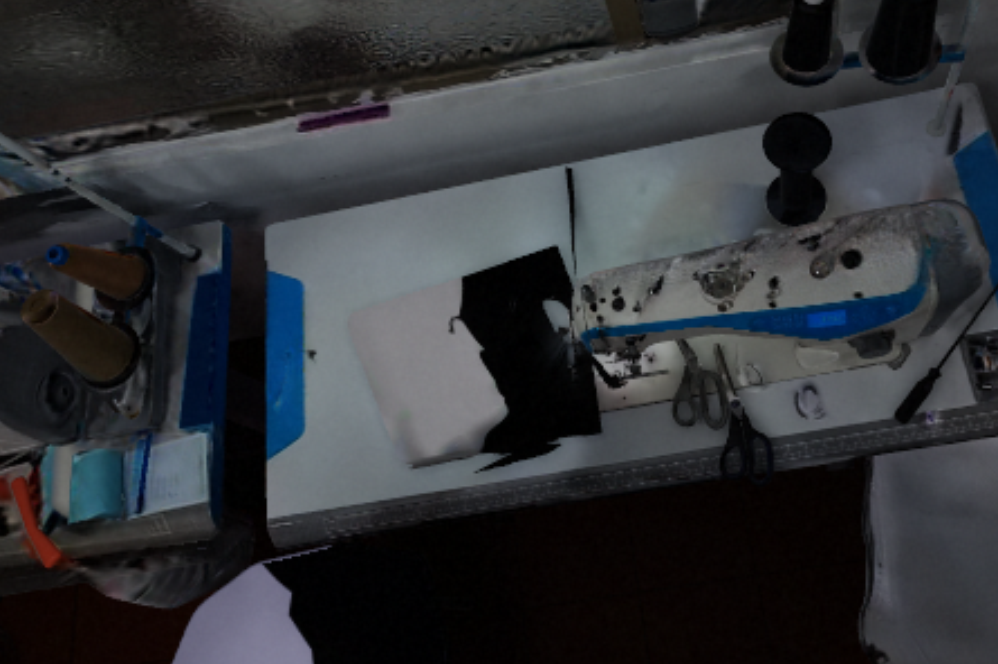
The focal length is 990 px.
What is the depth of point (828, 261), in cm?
127.5
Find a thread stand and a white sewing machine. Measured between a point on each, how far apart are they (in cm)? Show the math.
Thread stand: at (855, 59), depth ≈ 135.1 cm
White sewing machine: at (662, 299), depth ≈ 129.9 cm
Gap in the image plane ≈ 41.9 cm
Depth gap = 135.1 - 129.9 = 5.2 cm
Total distance = √(gap in the image plane² + depth gap²) = √(41.9² + 5.2²) = 42.2 cm
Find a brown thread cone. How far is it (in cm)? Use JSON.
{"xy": [111, 277], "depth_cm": 145.5}
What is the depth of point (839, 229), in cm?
129.0
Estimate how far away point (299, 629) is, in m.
1.61
